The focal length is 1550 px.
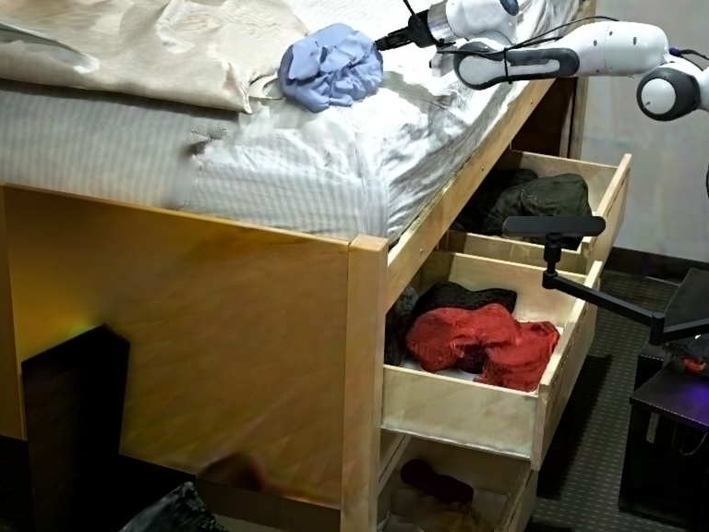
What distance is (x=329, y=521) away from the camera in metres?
3.357

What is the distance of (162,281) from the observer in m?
3.160

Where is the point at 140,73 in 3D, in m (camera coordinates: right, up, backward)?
(-0.444, 0.400, -3.231)

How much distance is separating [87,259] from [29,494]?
1.008 meters

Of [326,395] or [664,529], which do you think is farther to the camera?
[664,529]

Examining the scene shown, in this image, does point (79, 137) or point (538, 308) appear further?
point (538, 308)

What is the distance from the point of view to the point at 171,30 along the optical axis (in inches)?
133.51

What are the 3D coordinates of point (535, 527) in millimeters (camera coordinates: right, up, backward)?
(457, -659, -3893)

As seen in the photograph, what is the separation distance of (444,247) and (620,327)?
4.184 feet

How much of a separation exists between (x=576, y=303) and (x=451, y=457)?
70.3cm

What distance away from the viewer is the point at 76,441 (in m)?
3.378

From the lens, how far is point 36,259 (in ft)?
10.638

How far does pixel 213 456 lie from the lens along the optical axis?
3301 millimetres

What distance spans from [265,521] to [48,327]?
2.085 ft

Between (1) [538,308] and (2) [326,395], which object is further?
(1) [538,308]

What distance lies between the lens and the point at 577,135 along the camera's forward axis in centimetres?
499.3

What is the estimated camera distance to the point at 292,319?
3093mm
